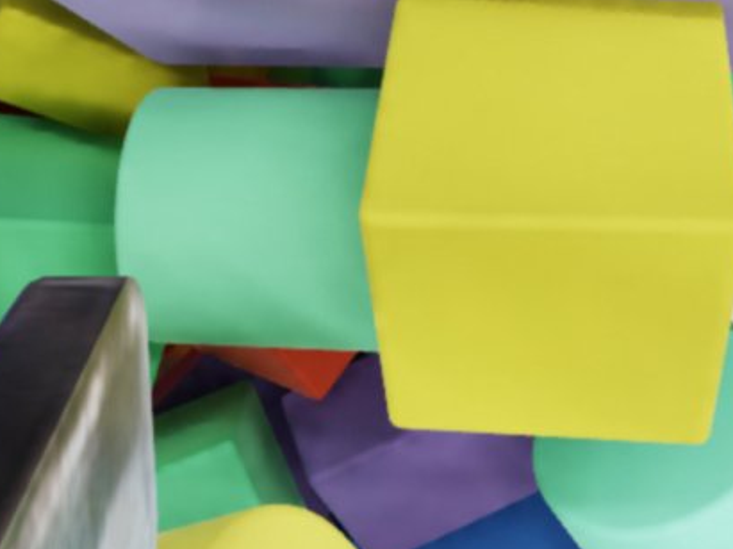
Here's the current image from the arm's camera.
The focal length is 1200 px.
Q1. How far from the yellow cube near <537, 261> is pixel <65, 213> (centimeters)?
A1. Roughly 7.6 cm

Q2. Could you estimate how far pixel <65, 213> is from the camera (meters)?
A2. Roughly 0.164 m

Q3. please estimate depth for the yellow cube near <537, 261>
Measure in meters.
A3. Roughly 0.116 m

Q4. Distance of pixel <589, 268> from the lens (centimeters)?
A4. Roughly 11.5 cm

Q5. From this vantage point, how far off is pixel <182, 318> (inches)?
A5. Roughly 6.1 in

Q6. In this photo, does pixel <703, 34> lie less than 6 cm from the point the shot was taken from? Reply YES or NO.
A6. NO

